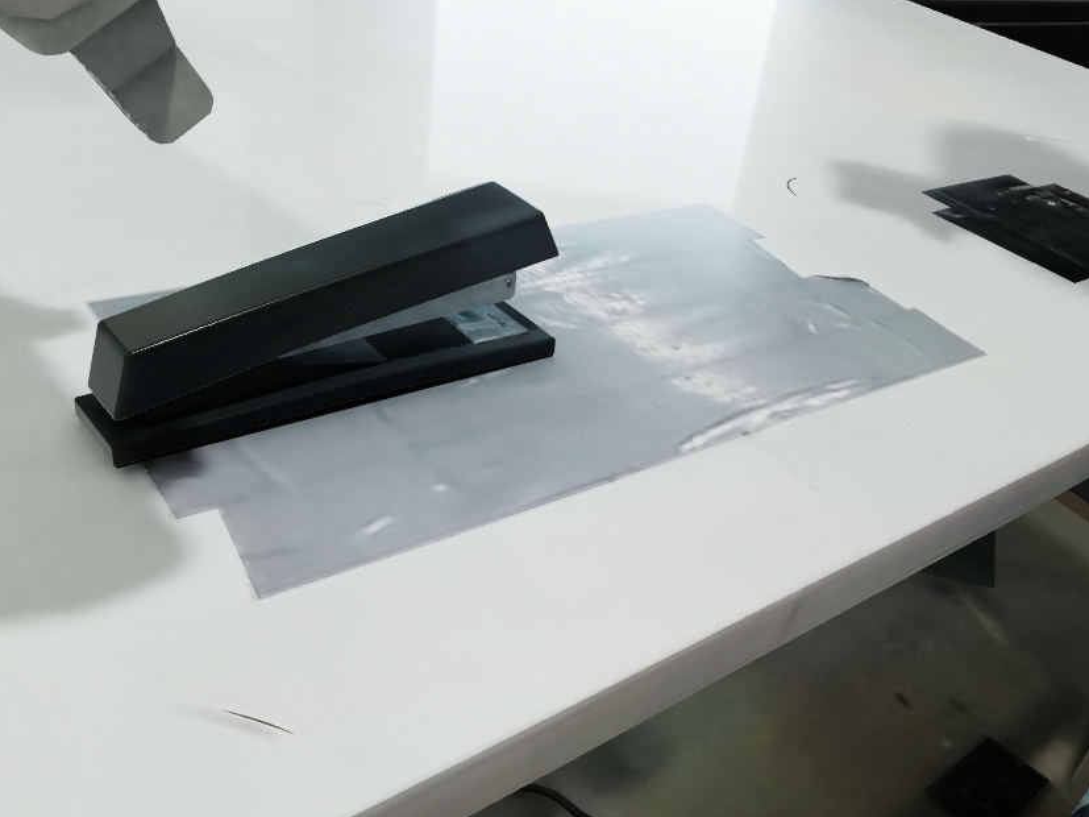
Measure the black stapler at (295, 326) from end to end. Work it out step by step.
True span ≈ 15.2 cm
Edges: (88, 380), (531, 266)
Span in the image = √((531 − 88)² + (380 − 266)²) = 457 px
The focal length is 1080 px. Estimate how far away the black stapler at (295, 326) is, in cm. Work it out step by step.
Distance from the camera = focal length × true span ÷ span in the image = 1080 × 15.2 ÷ 457 = 35.9 cm
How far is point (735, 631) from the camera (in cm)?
33.0
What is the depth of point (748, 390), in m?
0.440
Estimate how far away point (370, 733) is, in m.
0.269
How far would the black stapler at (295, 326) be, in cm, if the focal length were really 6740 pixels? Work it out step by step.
Distance from the camera = focal length × true span ÷ span in the image = 6740 × 15.2 ÷ 457 = 224.2 cm
